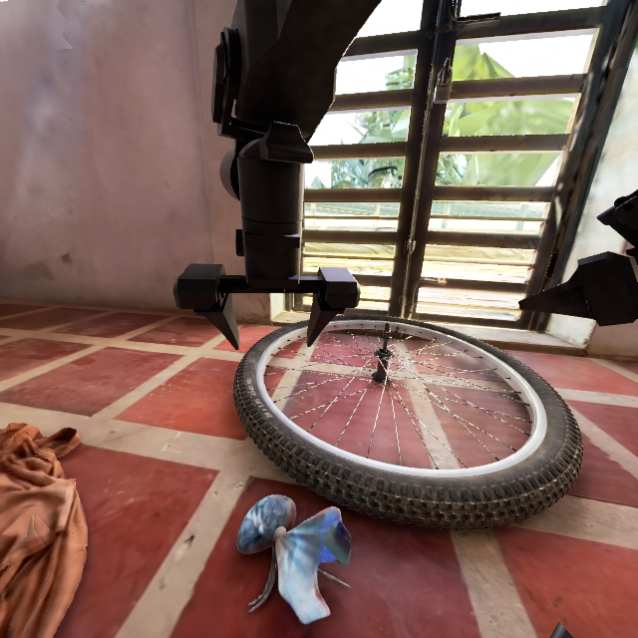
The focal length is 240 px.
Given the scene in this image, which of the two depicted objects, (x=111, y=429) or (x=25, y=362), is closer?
(x=111, y=429)

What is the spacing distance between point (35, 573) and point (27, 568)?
13mm

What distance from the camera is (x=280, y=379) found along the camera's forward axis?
1.843 feet

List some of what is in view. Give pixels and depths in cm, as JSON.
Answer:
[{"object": "bicycle wheel", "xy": [552, 468], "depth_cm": 29.5}]

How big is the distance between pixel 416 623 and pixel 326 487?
4.79 inches

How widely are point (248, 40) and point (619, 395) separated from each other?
891mm

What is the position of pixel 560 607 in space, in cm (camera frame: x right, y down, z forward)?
(21.4, 25.5, 21.5)

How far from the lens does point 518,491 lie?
0.266 m

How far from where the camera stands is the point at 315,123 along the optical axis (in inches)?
7.56

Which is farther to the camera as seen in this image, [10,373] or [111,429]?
[10,373]

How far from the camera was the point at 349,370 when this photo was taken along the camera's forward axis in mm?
613

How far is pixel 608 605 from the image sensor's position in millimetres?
217

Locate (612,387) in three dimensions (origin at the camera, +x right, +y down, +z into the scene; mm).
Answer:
(701, 163, 580)

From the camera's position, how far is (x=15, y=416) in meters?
0.421

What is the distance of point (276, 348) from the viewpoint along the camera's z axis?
62.9cm

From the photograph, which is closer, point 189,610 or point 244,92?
point 244,92

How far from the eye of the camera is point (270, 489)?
0.309m

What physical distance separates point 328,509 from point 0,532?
0.313 meters
